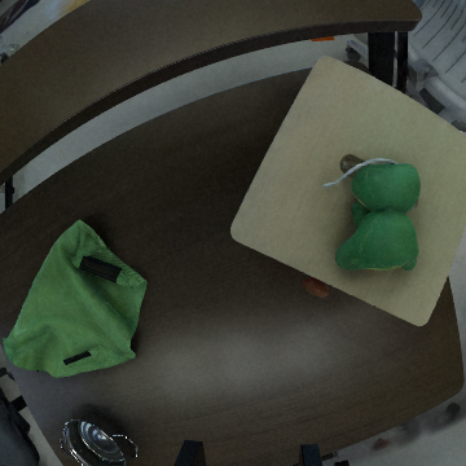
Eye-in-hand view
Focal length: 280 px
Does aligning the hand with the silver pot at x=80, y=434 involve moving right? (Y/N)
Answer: N.
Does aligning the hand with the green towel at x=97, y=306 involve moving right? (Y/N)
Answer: N.
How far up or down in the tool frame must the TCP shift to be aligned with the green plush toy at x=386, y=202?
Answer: Up: 11.6 centimetres.
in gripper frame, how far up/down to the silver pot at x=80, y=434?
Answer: Down: 16.8 centimetres.
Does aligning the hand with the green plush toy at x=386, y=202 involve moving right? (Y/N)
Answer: Y.
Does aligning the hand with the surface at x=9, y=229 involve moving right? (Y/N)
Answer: N.
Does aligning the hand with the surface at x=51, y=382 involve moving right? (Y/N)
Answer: N.
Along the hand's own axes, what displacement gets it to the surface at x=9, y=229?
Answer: Left: 35.8 centimetres, up: 12.4 centimetres, forward: 17.6 centimetres.
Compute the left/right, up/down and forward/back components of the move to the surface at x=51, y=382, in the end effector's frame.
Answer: Left: 29.7 centimetres, down: 8.9 centimetres, forward: 17.5 centimetres.
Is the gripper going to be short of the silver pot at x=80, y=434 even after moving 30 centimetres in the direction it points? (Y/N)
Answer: N.
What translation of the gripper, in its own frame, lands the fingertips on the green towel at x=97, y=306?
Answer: Left: 17.4 centimetres, up: 3.3 centimetres, forward: 15.5 centimetres.
